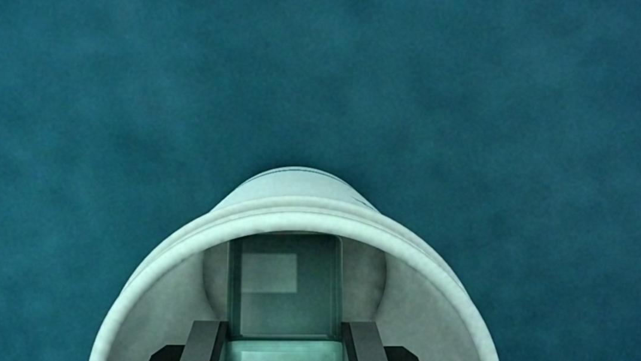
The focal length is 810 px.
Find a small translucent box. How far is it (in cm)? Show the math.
Position in the image: (265, 302)
Opposite edges: (226, 319), (342, 319)
Size in the image = 342 − 226 = 116 px
Actual size ≈ 2.2 cm
Distance from the camera = focal length × actual size / size in the image = 810 × 2.2 / 116 = 15.4 cm
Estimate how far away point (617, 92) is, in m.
0.225
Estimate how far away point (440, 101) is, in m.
0.227
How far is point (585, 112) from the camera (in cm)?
22.7
